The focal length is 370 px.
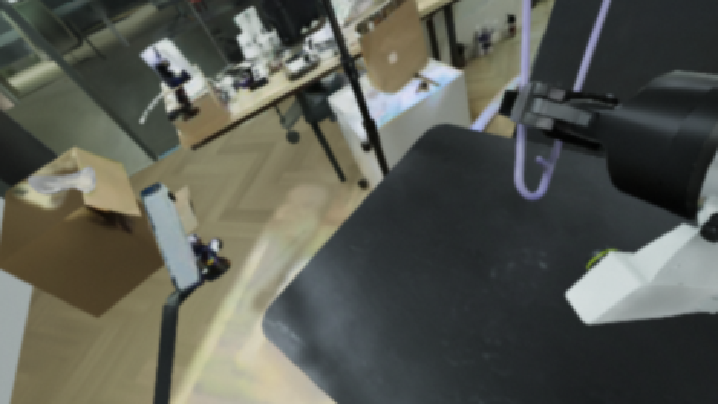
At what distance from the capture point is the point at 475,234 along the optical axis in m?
0.745

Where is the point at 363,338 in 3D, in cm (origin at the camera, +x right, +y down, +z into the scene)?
(1.2, 25.3, 67.7)

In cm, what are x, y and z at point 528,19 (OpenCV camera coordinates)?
(15.0, -15.9, 32.2)

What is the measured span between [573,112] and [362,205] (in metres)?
0.695

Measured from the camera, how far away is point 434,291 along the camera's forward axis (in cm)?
69.3

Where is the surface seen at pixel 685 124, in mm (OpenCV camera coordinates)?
(160, -37, 175)

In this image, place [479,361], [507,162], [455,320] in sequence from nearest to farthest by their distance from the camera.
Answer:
[479,361], [455,320], [507,162]

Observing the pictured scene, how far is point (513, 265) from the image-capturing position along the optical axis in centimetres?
67.4

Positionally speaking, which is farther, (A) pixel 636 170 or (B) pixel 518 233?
(B) pixel 518 233

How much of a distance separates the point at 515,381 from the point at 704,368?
0.251 m

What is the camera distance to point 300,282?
0.813 m

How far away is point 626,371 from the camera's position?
50.9 centimetres

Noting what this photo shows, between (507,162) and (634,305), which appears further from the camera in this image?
(507,162)

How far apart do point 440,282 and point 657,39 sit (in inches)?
31.03

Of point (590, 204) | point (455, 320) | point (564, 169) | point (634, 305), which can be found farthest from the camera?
point (564, 169)

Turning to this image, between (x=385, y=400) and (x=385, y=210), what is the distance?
410 millimetres

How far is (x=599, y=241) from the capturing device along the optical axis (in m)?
0.649

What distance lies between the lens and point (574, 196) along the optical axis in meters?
0.727

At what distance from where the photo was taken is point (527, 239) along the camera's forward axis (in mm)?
699

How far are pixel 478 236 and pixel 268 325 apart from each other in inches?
18.30

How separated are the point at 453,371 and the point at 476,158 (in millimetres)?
499

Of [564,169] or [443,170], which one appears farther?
[443,170]

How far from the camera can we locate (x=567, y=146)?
3.450ft
